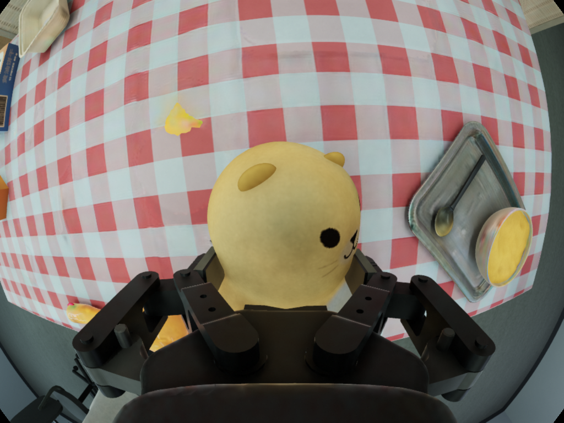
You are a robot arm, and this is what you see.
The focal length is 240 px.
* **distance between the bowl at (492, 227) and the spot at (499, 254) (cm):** 4.7
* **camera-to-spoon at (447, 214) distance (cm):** 25.6
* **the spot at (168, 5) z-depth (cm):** 20.4
